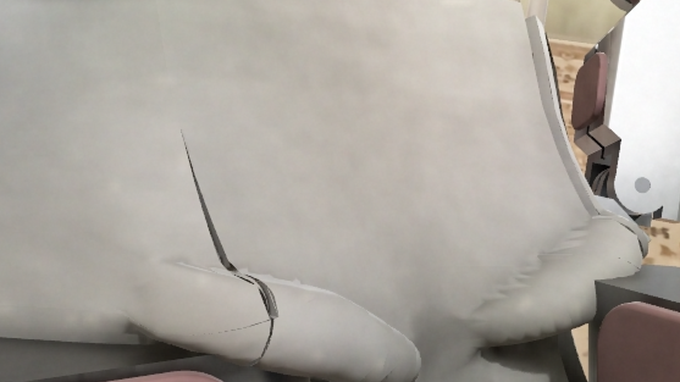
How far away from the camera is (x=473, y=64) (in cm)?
15.5

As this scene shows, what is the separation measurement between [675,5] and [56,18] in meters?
0.193

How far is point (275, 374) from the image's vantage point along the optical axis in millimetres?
103

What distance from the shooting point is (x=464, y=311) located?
139 mm

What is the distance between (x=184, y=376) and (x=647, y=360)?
0.069 m

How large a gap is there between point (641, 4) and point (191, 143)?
0.179m

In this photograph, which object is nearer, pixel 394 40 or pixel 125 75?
pixel 125 75

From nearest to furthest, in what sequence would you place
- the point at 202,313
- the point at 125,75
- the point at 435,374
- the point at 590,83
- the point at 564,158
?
1. the point at 202,313
2. the point at 125,75
3. the point at 435,374
4. the point at 564,158
5. the point at 590,83

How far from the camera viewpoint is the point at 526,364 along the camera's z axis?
148 millimetres

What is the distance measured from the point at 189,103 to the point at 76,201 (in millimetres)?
22

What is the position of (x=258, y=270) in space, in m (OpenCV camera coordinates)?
(-0.011, 0.011, 0.108)

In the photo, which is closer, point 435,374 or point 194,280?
point 194,280

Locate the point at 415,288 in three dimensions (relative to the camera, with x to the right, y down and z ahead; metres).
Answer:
(0.013, 0.017, 0.135)

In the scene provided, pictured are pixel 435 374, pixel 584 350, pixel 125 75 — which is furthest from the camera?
pixel 584 350

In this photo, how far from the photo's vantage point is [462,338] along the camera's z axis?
0.460 ft

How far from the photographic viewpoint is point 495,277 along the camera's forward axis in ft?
0.469

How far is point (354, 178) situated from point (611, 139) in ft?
0.460

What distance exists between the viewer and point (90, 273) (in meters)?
0.107

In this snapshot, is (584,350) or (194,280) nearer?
(194,280)

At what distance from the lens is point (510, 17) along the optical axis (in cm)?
16.3

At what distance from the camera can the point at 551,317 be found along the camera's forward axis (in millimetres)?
133

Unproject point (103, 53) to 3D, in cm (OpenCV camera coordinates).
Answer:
(-3.5, -2.0, 12.1)

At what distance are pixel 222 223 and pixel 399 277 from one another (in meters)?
0.035
